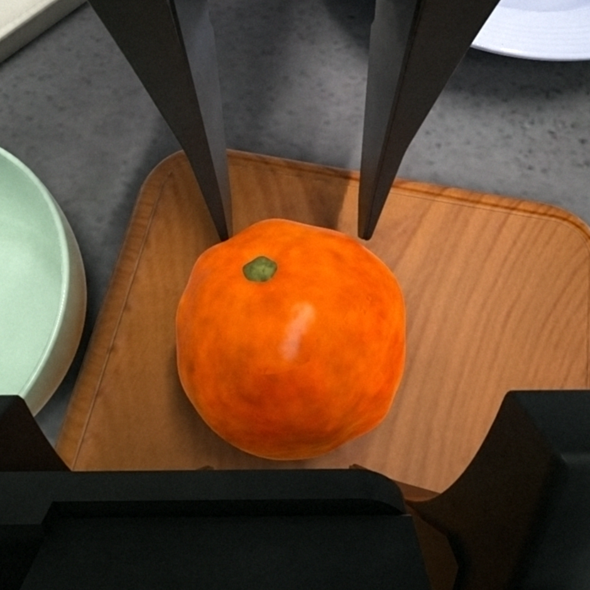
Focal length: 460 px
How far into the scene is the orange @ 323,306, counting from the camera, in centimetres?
11.6 centimeters
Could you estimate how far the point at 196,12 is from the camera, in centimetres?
12.2 centimeters
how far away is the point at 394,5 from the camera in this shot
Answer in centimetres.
11.8 centimeters
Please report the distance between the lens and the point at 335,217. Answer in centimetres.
20.8 centimeters
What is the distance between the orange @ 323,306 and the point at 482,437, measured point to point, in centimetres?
10.6 centimeters
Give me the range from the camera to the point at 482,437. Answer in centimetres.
18.1 centimeters
